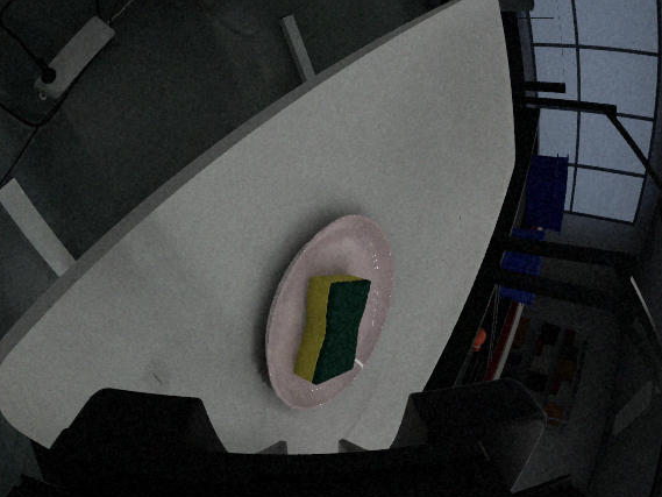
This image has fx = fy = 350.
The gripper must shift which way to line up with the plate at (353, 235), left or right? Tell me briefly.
For the plate, it's right.
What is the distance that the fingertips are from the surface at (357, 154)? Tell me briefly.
24.7 centimetres in a straight line.
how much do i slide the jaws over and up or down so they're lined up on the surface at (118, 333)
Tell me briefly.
Shift it 10.7 centimetres left and 3.1 centimetres up.
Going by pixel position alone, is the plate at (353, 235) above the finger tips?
Yes.
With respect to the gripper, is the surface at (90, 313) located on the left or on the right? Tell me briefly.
Looks like left.
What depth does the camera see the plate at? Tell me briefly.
Somewhere near 32.2 centimetres.
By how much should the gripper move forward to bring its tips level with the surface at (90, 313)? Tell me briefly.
Approximately 3.3 centimetres.
